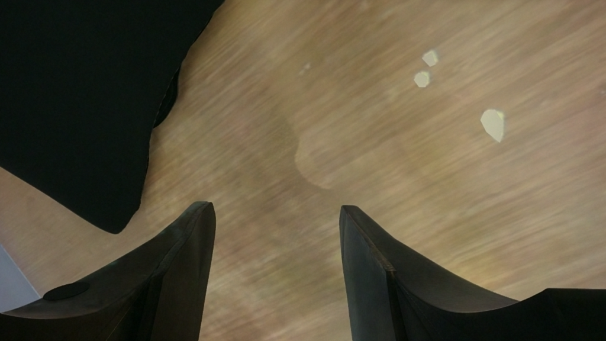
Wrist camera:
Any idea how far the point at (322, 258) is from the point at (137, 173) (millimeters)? A straight line from the point at (322, 258) to the point at (137, 173) would be 121mm long.
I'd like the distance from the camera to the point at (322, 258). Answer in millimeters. The point at (322, 258) is at a depth of 255mm.
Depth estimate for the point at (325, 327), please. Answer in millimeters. From the lens, the point at (325, 327) is about 269mm away.
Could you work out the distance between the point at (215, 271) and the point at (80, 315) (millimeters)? The straight-line distance between the point at (215, 271) and the point at (80, 315) is 226mm.
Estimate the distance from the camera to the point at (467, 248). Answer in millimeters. The point at (467, 248) appears at a camera distance of 229mm.
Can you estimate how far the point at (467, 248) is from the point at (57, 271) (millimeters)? From the point at (57, 271) to the point at (467, 248) it is 298mm.
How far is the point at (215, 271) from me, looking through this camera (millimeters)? From the lens, the point at (215, 271) is about 281mm away.
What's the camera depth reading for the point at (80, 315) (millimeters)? The point at (80, 315) lies at roughly 61mm from the camera.
